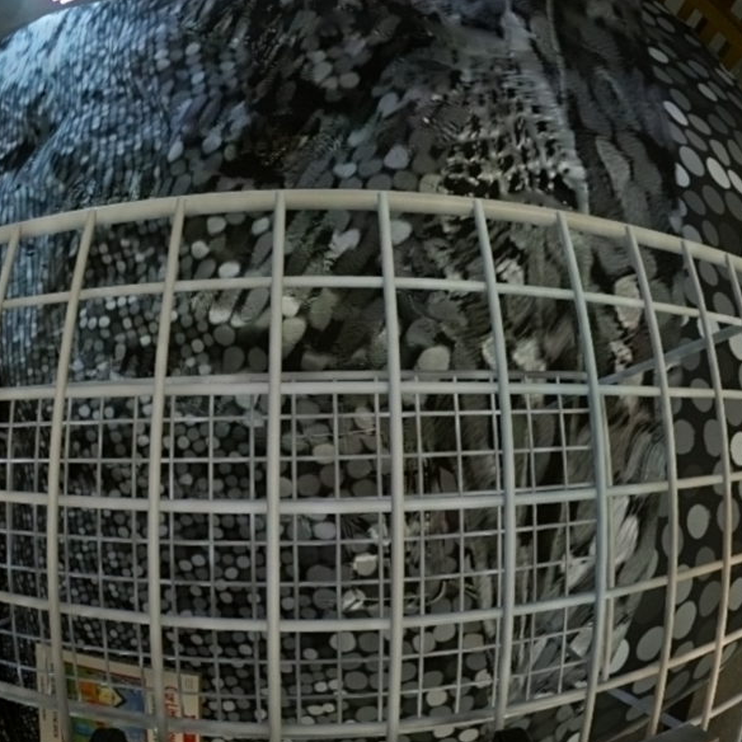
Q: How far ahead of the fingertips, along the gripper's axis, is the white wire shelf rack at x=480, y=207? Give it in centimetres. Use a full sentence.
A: Measured along the approach axis, the fingertips are short of the white wire shelf rack at x=480, y=207 by 4.1 cm.
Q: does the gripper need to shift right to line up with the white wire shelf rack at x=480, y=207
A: Yes
